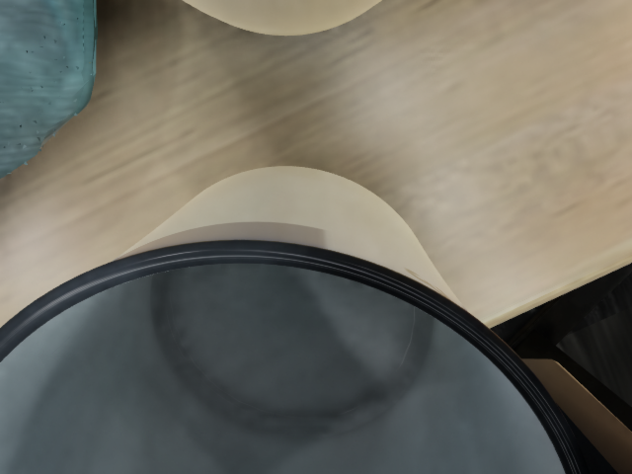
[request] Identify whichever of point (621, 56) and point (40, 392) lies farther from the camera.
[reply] Point (621, 56)
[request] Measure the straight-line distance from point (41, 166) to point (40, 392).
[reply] Approximately 11.9 cm
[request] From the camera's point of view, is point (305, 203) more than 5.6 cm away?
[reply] Yes
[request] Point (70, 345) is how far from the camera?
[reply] Approximately 10.2 cm
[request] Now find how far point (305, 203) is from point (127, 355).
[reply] Approximately 5.7 cm
